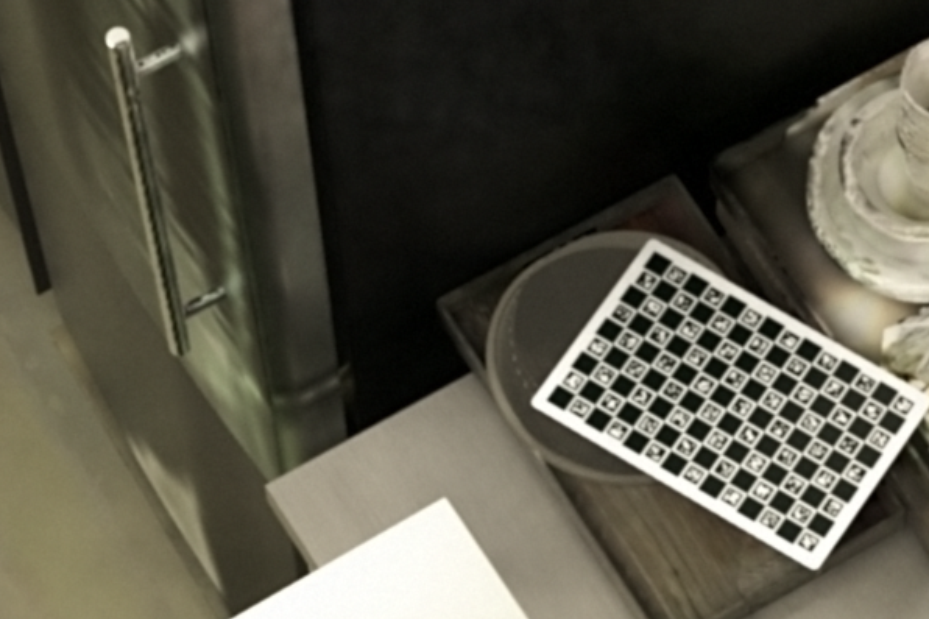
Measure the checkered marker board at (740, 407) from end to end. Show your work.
Physical size: about 30.1 cm
Edges: (590, 320), (874, 486)
Apparent size = sqrt((874 - 590)^2 + (486 - 320)^2) = 329 px
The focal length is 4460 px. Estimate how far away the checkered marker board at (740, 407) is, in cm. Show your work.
Distance from the camera = focal length * physical size / apparent size = 4460 * 30.1 / 329 = 408.0 cm
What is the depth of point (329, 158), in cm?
375.5
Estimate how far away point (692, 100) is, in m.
4.052
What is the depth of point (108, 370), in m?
4.862
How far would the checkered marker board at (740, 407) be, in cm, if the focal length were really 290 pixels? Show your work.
Distance from the camera = focal length * physical size / apparent size = 290 * 30.1 / 329 = 26.5 cm
